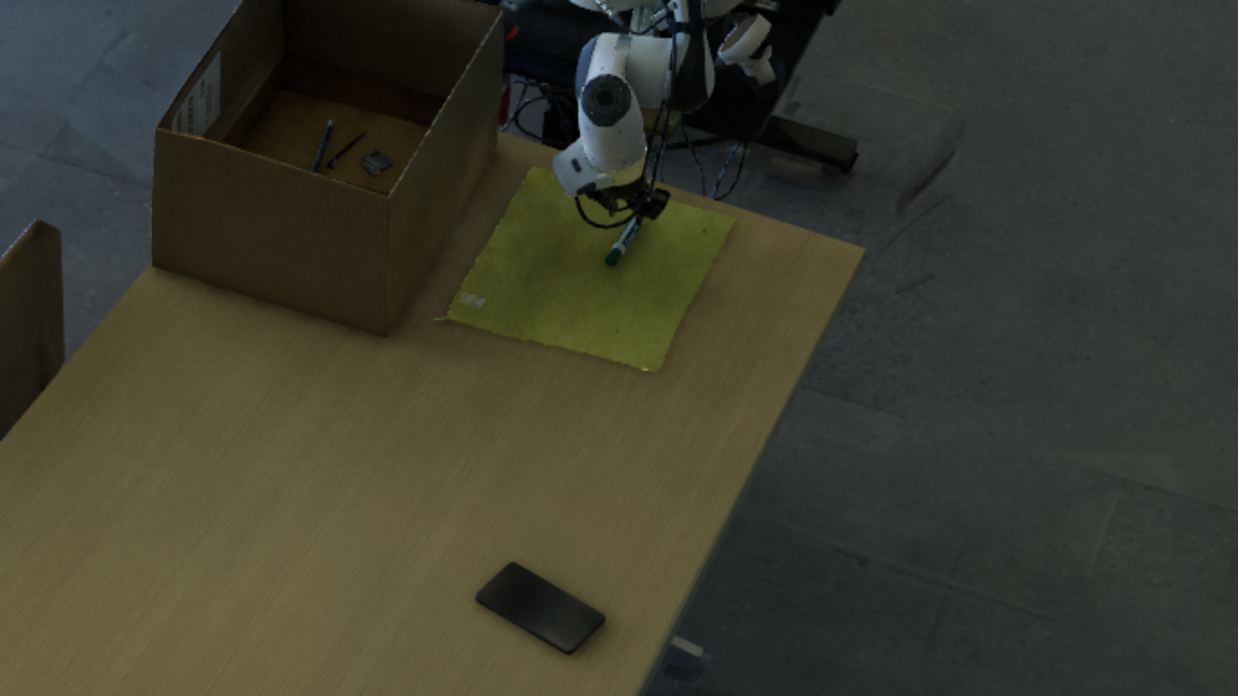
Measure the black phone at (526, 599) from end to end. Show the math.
True size ~ 15.5 cm
Opposite edges: (490, 578), (590, 637)
Size in pixels = sqrt((590 - 490)**2 + (637 - 578)**2) = 116 px
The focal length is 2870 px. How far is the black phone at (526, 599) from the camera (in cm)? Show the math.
Distance from the camera = focal length * true size / size in pixels = 2870 * 15.5 / 116 = 383.5 cm
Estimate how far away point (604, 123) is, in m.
3.818
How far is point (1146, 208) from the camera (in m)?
5.496
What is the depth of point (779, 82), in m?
4.308
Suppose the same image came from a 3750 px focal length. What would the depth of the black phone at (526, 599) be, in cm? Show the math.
Distance from the camera = focal length * true size / size in pixels = 3750 * 15.5 / 116 = 501.1 cm
